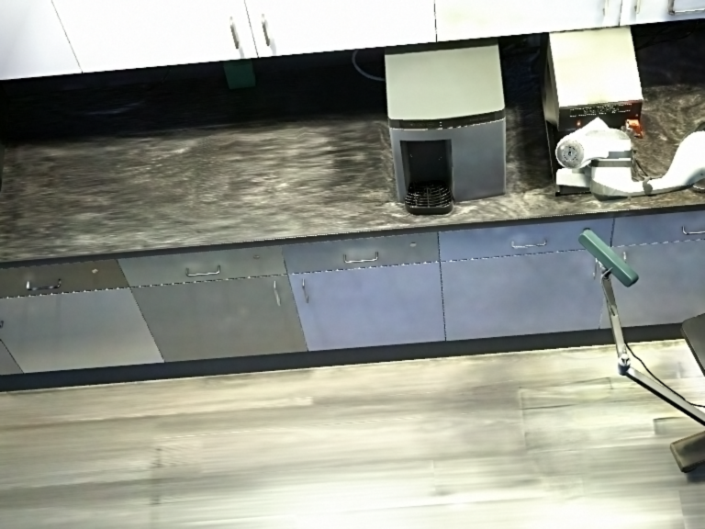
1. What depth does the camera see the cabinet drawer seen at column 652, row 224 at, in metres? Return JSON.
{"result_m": 4.02}
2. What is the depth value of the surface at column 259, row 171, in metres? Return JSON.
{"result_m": 4.11}
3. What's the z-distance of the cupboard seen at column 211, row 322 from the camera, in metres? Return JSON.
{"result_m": 4.42}
